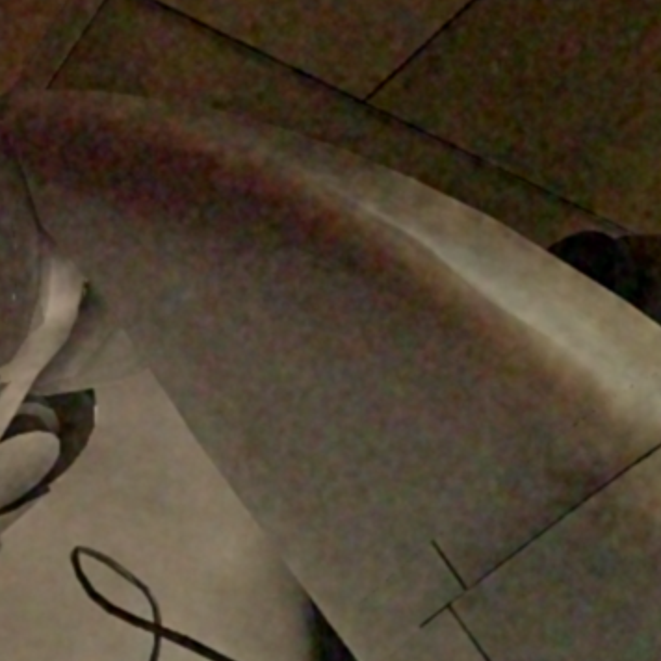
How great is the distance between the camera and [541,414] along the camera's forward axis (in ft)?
0.630

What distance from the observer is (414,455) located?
20.4 centimetres

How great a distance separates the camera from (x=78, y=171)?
0.866 ft

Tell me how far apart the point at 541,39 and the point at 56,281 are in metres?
0.344

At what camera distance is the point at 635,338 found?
21.4cm

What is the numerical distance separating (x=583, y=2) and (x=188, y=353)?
14.09 inches

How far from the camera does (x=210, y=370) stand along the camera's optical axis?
0.240 meters

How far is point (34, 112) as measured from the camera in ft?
0.923

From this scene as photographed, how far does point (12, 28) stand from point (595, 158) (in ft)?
1.154

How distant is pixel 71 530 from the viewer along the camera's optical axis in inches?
25.91

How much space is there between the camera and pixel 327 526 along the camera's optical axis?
22.0cm

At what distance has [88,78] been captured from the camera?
0.518 metres

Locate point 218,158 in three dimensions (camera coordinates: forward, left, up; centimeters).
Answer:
(24.4, 2.8, 4.1)

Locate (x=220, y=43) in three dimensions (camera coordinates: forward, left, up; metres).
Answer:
(0.510, 0.057, 0.142)

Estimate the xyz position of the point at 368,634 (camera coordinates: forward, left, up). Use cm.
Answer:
(21.6, -0.9, -7.0)
